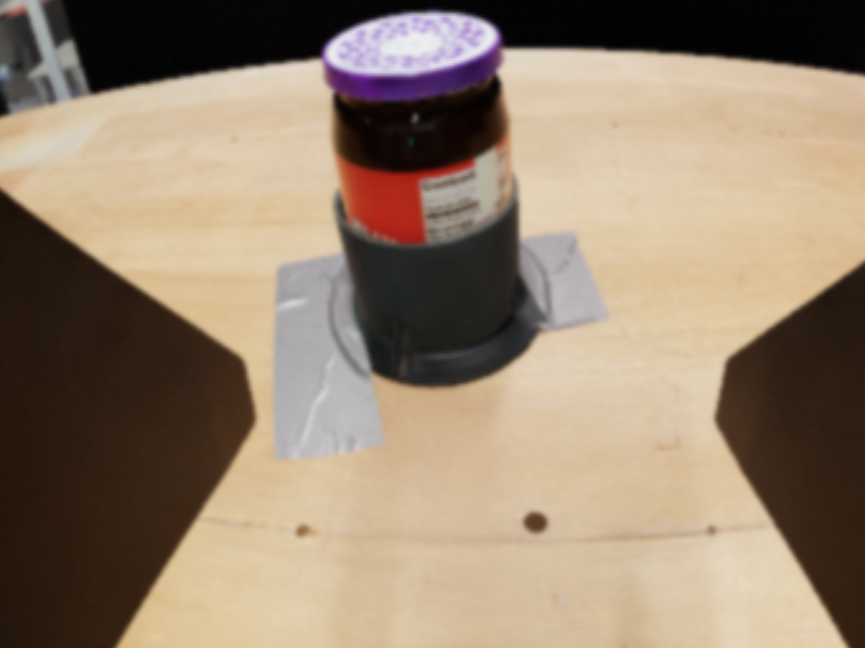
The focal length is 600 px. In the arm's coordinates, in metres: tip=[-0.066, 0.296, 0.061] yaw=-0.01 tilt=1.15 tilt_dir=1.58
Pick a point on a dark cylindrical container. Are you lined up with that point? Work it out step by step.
Dark cylindrical container: pixel (426, 191)
Spot straight below the gripper: (499, 616)
Gap right in the image ~ -0.024 m
Gap up in the image ~ 0.120 m
Image right, in the arm's axes = (cos(yaw), sin(yaw)) = (cos(-0.01), sin(-0.01)) = (1.000, -0.010)
Image up, in the arm's axes = (-sin(yaw), cos(yaw)) = (0.010, 1.000)
Move = gap right * image right + gap up * image up = -0.024 * (1.000, -0.010) + 0.120 * (0.010, 1.000) = (-0.023, 0.120) m
New position = tip + move = (-0.066, 0.296) + (-0.023, 0.120) = (-0.089, 0.416) m
Length of the move = sqrt((-0.023)**2 + 0.120**2) = 0.122 m
Lined up (within 0.02 m)? 0.122 >= 0.02, so no
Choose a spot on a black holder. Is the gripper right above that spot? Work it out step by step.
Black holder: pixel (451, 283)
Spot straight below the gripper: (499, 616)
Gap right in the image ~ -0.018 m
Gap up in the image ~ 0.118 m
Image right, in the arm's axes = (cos(yaw), sin(yaw)) = (cos(-0.01), sin(-0.01)) = (1.000, -0.010)
Image up, in the arm's axes = (-sin(yaw), cos(yaw)) = (0.010, 1.000)
Move = gap right * image right + gap up * image up = -0.018 * (1.000, -0.010) + 0.118 * (0.010, 1.000) = (-0.017, 0.118) m
New position = tip + move = (-0.066, 0.296) + (-0.017, 0.118) = (-0.083, 0.414) m
Length of the move = sqrt((-0.017)**2 + 0.118**2) = 0.119 m
Lined up (within 0.02 m)? 0.119 >= 0.02, so no
